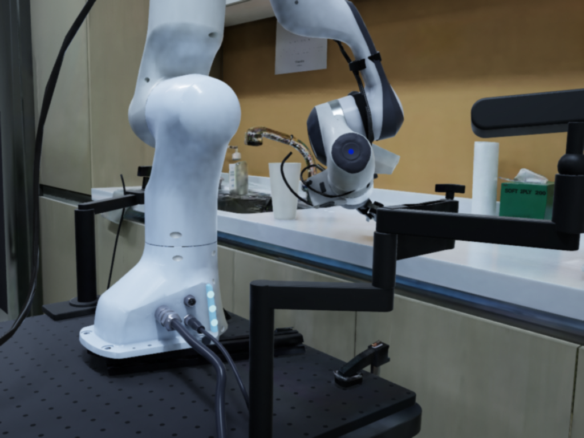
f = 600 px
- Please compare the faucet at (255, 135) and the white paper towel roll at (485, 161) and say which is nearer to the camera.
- The white paper towel roll
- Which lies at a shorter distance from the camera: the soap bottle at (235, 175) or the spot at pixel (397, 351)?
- The spot at pixel (397, 351)
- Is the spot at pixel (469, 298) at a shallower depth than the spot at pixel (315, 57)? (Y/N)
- Y
